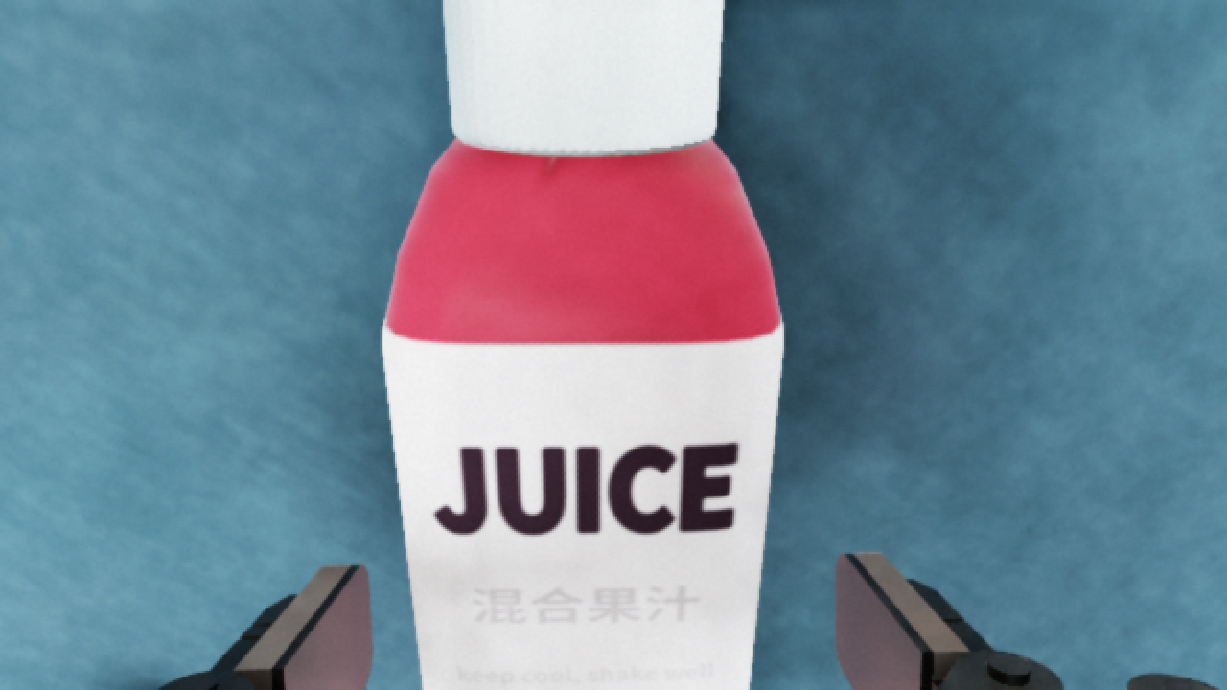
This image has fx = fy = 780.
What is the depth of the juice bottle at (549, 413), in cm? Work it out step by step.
Real size ≈ 5.3 cm
Edge pixels: (389, 413), (776, 413)
Size in pixels = 776 - 389 = 387 px
Depth = focal length · real size / size in pixels = 780 · 5.3 / 387 = 10.7 cm
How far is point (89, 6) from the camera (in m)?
0.13
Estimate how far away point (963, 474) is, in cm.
17.6
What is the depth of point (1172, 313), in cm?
16.2
